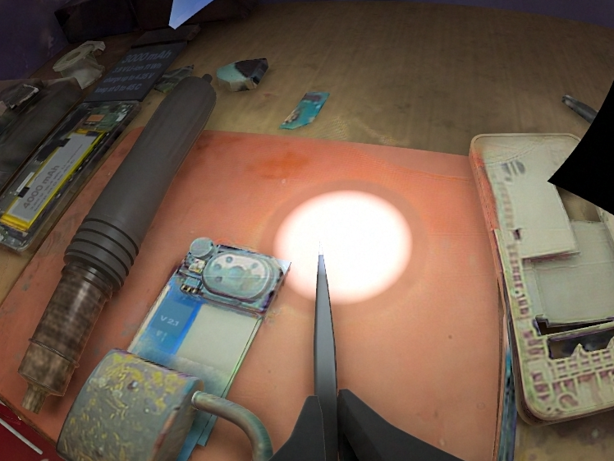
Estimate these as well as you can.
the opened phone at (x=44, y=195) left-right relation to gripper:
Left
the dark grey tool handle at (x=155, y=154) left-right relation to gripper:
Left
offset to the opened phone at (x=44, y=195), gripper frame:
18 cm left, 5 cm up and 13 cm forward
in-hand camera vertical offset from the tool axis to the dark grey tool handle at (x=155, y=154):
7 cm up
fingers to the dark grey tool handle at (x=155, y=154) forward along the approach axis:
10 cm
